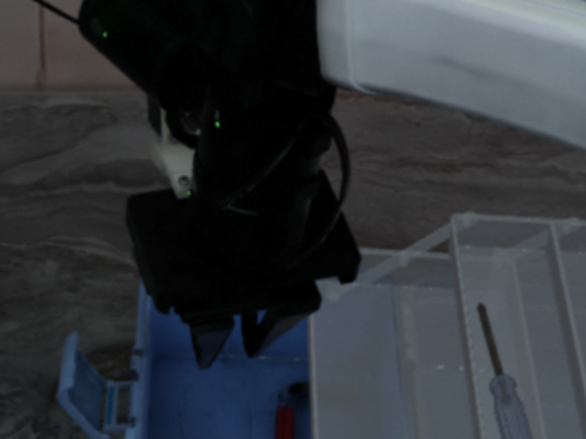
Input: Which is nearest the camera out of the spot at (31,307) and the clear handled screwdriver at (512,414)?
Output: The clear handled screwdriver at (512,414) is in front.
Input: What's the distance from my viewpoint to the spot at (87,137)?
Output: I'd say 150 cm.
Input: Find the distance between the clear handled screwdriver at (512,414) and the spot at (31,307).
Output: approx 37 cm
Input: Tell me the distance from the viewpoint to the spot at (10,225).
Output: 140 cm.
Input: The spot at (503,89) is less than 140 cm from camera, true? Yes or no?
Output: Yes.
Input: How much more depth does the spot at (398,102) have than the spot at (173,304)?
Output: Around 60 cm, I think.
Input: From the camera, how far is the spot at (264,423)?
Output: It's about 125 cm away.
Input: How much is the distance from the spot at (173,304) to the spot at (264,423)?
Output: Just about 30 cm.
